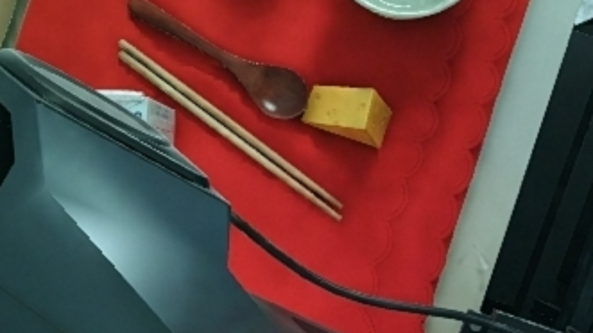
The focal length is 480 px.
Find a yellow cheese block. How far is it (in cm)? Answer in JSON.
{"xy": [369, 119], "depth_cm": 36.0}
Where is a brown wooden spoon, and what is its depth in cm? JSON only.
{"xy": [280, 90], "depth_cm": 40.4}
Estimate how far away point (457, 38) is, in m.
0.39
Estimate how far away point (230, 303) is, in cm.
13.6
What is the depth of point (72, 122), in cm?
12.3
